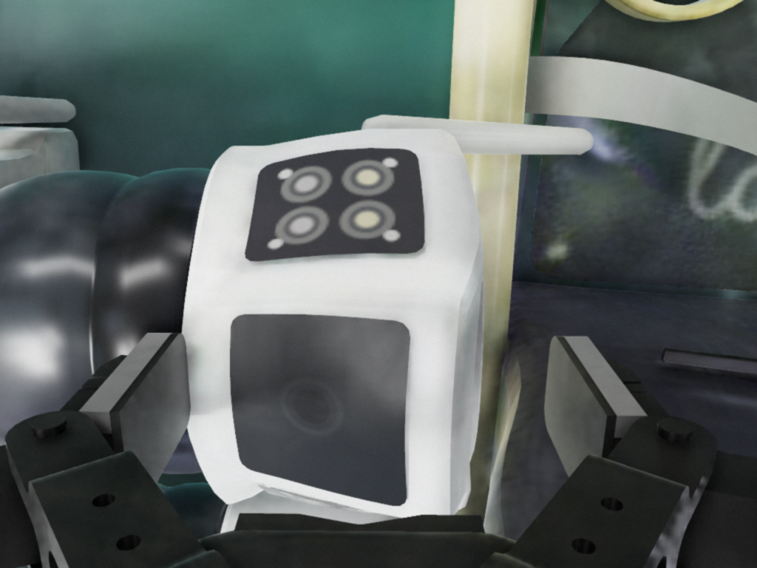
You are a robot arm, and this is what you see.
Gripper-to-surface at [1, 282] alignment offset, please. No need to be exact. Say it as you would aloud.
Answer:
eight centimetres to the left, two centimetres up
Is the pointing axis of your fingers within 3.1 centimetres of the surface at [371, 164]?
Answer:
no
Quick sanity check: is the surface at [346, 72] closer than 30 centimetres to the end effector tips?
Answer:
yes
If the gripper moves 2.4 centimetres in the direction it points, is it still short of the surface at [1, 282], or not?
Answer:
no
Along the tool's pointing axis, how far past the tip is the surface at [371, 164]? No need to be exact. Say it as you would aloud.
Answer:
two centimetres
